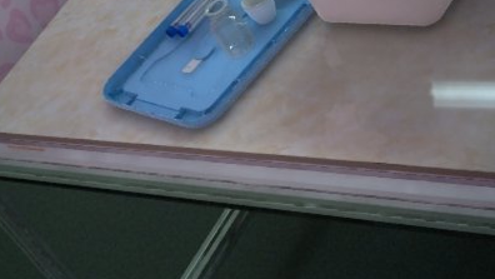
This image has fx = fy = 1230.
**The clear jar @ column 234, row 38 — how long is it? Round it. Write numbers in words.**
Nine centimetres.

**Could you tell me the width of the clear jar @ column 234, row 38? Round it. Write numbers in words.**
Four centimetres.

